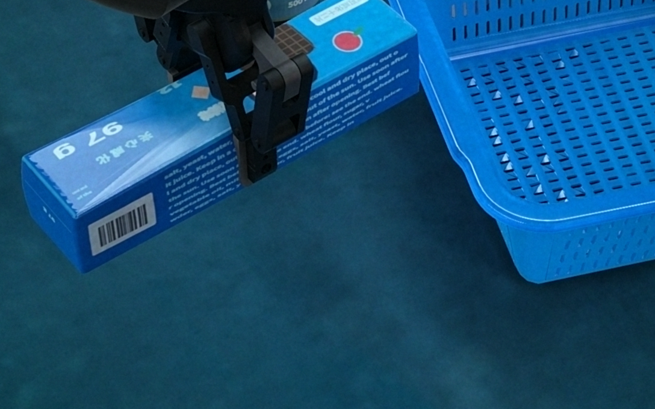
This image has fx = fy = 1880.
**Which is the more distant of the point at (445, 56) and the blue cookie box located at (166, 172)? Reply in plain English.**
The point at (445, 56) is further away.

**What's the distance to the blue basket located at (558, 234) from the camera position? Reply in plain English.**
It's about 41.2 inches away.

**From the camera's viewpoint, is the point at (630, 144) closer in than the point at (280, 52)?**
no

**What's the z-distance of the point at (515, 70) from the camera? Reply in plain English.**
48.0 inches or so.

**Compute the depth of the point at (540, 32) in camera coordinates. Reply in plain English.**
The camera is 48.6 inches from the point at (540, 32).

